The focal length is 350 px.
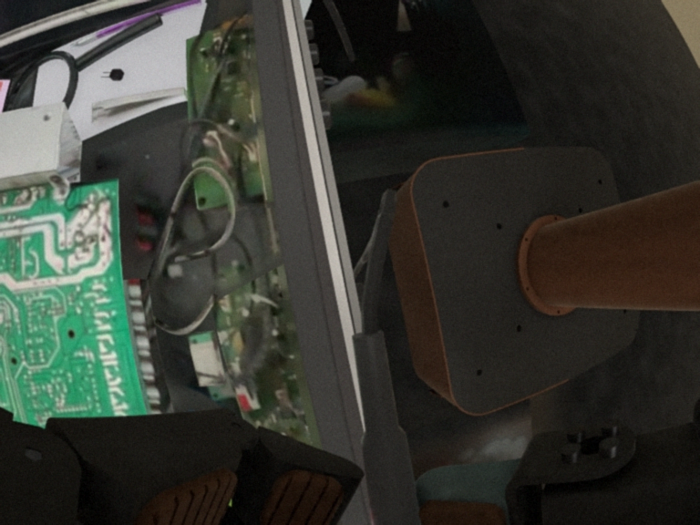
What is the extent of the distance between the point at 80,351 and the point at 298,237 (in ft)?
0.431

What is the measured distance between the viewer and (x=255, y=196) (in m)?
0.195

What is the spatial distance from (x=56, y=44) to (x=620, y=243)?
2.113 feet

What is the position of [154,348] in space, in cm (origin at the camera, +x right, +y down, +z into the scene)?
(-10.6, 4.7, 16.4)

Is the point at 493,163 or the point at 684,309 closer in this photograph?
the point at 684,309

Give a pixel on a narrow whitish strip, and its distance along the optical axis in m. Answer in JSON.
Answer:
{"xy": [155, 98], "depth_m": 0.192}

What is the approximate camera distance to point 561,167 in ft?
1.995

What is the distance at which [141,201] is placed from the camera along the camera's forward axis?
0.668 feet

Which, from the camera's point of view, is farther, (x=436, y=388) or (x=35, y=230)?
(x=436, y=388)

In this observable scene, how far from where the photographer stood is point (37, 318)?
12.8 cm

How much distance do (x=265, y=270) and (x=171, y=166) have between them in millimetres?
97

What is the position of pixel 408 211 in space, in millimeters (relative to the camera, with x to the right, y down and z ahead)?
(101, -89, 588)

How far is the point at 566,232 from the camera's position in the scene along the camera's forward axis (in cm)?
47.1

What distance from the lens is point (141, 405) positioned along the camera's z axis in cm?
14.9

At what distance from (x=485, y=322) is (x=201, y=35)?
56.5 centimetres

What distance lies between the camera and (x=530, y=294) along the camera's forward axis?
0.563 m

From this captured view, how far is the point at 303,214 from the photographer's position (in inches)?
5.38

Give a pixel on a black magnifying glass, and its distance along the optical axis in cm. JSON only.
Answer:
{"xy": [80, 60], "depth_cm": 17.9}

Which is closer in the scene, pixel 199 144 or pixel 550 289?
pixel 199 144
